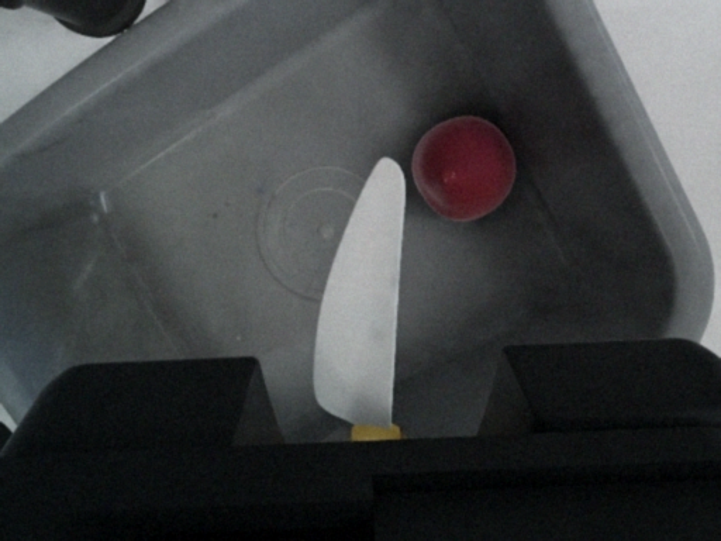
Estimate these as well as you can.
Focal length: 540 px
Let me know the depth of point x=434, y=83. In centimetres, please. Format: JSON
Answer: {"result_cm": 22}
What is the Euclidean distance between point x=434, y=83 and point x=376, y=17, in centimetres? Format: JSON
Answer: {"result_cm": 4}
How much distance separates the camera from the knife at x=359, y=321, in centimetres? Format: JSON
Answer: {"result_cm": 16}
If you stretched a string from the knife at x=359, y=321 straight to the dark red toy at x=464, y=181, how long would it be, in centimetres? Format: JSON
Answer: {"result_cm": 7}
Hey, which is nearer the camera, point x=528, y=182 or point x=707, y=516? Format: JSON
Answer: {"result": "point x=707, y=516"}
Which has the lower depth value, point x=376, y=17 or the dark red toy at x=464, y=181? Format: JSON
Answer: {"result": "dark red toy at x=464, y=181"}
